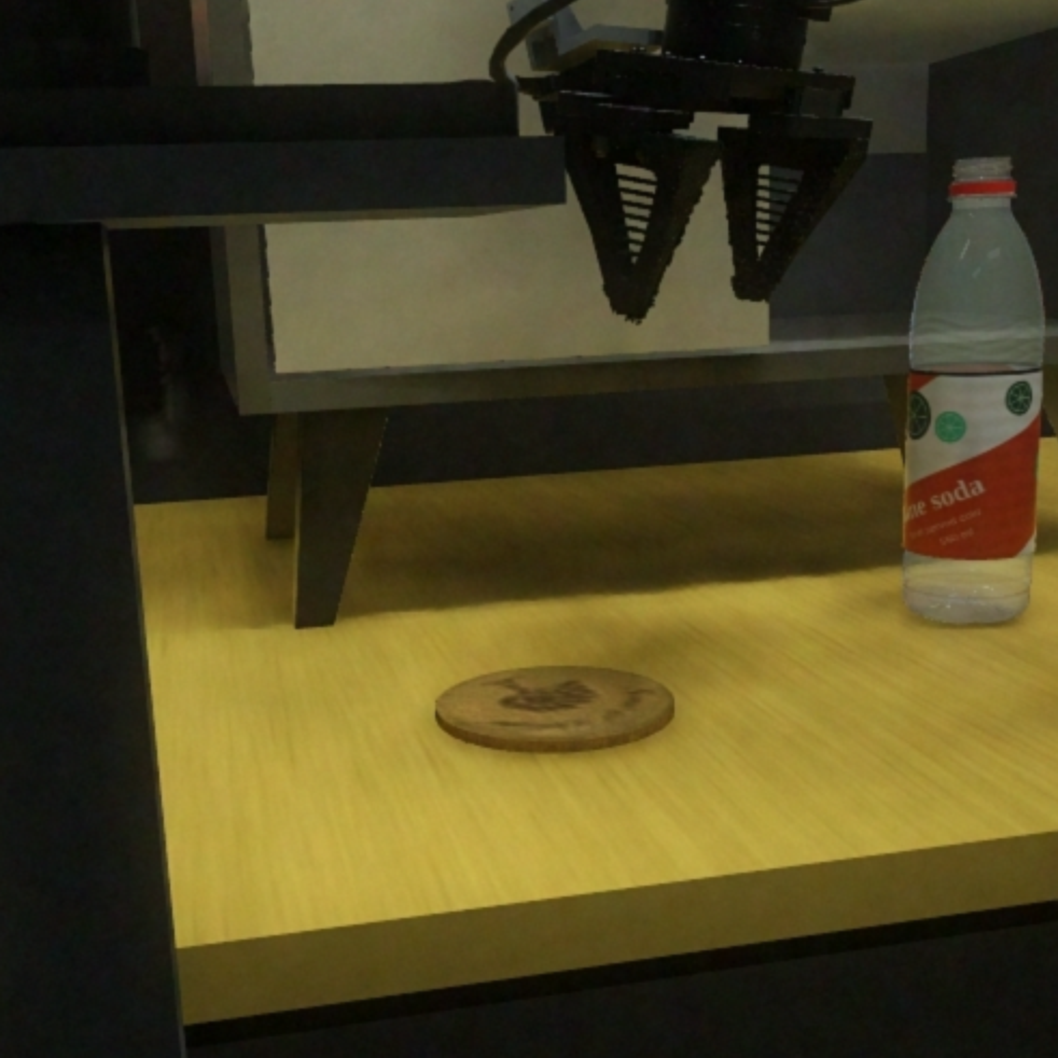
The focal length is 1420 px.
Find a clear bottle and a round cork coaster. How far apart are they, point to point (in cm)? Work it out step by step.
Clear bottle: at (966, 408), depth ≈ 68.2 cm
Round cork coaster: at (561, 707), depth ≈ 59.5 cm
Difference across the image ≈ 24.3 cm
Depth difference = 68.2 - 59.5 = 8.7 cm
Total distance = sqrt(difference across the image^2 + depth difference^2) = sqrt(24.3^2 + 8.7^2) = 25.8 cm
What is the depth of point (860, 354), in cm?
77.6
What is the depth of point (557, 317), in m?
0.730
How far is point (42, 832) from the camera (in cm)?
28.4
